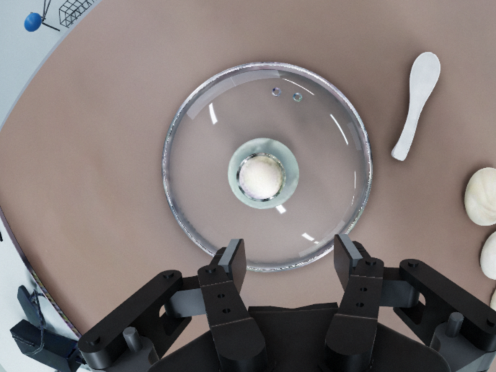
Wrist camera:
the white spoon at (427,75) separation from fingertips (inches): 11
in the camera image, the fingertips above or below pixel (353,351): above
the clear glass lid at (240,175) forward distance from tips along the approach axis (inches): 3
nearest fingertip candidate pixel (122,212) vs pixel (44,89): pixel (122,212)
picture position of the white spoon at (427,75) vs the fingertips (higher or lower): higher
